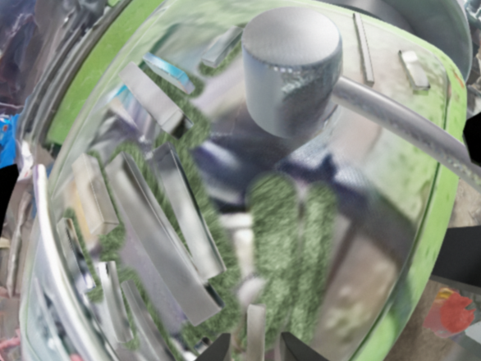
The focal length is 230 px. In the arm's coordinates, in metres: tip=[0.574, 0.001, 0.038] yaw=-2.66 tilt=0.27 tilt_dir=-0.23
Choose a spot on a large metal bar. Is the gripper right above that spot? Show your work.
Large metal bar: at (172, 264)
Spot straight below the gripper: (258, 334)
Gap right in the image ≈ -0.045 m
Gap up in the image ≈ 0.036 m
Image right, in the arm's axes = (cos(yaw), sin(yaw)) = (cos(-2.66), sin(-2.66)) = (-0.886, -0.463)
Image up, in the arm's axes = (-sin(yaw), cos(yaw)) = (0.463, -0.886)
Move = gap right · image right + gap up · image up = -0.045 · (-0.886, -0.463) + 0.036 · (0.463, -0.886) = (0.057, -0.011) m
Goal = tip + move = (0.574, 0.001) + (0.057, -0.011) = (0.631, -0.010) m
Distance to move = √(0.057² + (-0.011)²) = 0.058 m
Lined up (within 0.02 m)? 0.058 ≥ 0.02, so no
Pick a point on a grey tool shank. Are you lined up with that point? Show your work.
Grey tool shank: at (196, 226)
Spot straight below the gripper: (258, 334)
Gap right in the image ≈ -0.033 m
Gap up in the image ≈ 0.057 m
Image right, in the arm's axes = (cos(yaw), sin(yaw)) = (cos(-2.66), sin(-2.66)) = (-0.886, -0.463)
Image up, in the arm's axes = (-sin(yaw), cos(yaw)) = (0.463, -0.886)
Move = gap right · image right + gap up · image up = -0.033 · (-0.886, -0.463) + 0.057 · (0.463, -0.886) = (0.056, -0.035) m
Goal = tip + move = (0.574, 0.001) + (0.056, -0.035) = (0.630, -0.034) m
Distance to move = √(0.056² + (-0.035)²) = 0.066 m
Lined up (within 0.02 m)? 0.066 ≥ 0.02, so no
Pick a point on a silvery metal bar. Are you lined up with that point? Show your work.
Silvery metal bar: at (114, 290)
Spot straight below the gripper: (258, 334)
Gap right in the image ≈ -0.093 m
Gap up in the image ≈ 0.012 m
Image right, in the arm's axes = (cos(yaw), sin(yaw)) = (cos(-2.66), sin(-2.66)) = (-0.886, -0.463)
Image up, in the arm's axes = (-sin(yaw), cos(yaw)) = (0.463, -0.886)
Move = gap right · image right + gap up · image up = -0.093 · (-0.886, -0.463) + 0.012 · (0.463, -0.886) = (0.088, 0.032) m
Goal = tip + move = (0.574, 0.001) + (0.088, 0.032) = (0.662, 0.033) m
Distance to move = √(0.088² + 0.032²) = 0.094 m
Lined up (within 0.02 m)? 0.094 ≥ 0.02, so no
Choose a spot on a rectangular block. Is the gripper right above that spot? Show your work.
Rectangular block: at (96, 193)
Spot straight below the gripper: (258, 334)
Gap right in the image ≈ -0.106 m
Gap up in the image ≈ 0.076 m
Image right, in the arm's axes = (cos(yaw), sin(yaw)) = (cos(-2.66), sin(-2.66)) = (-0.886, -0.463)
Image up, in the arm's axes = (-sin(yaw), cos(yaw)) = (0.463, -0.886)
Move = gap right · image right + gap up · image up = -0.106 · (-0.886, -0.463) + 0.076 · (0.463, -0.886) = (0.129, -0.018) m
Goal = tip + move = (0.574, 0.001) + (0.129, -0.018) = (0.703, -0.017) m
Distance to move = √(0.129² + (-0.018)²) = 0.130 m
Lined up (within 0.02 m)? 0.130 ≥ 0.02, so no
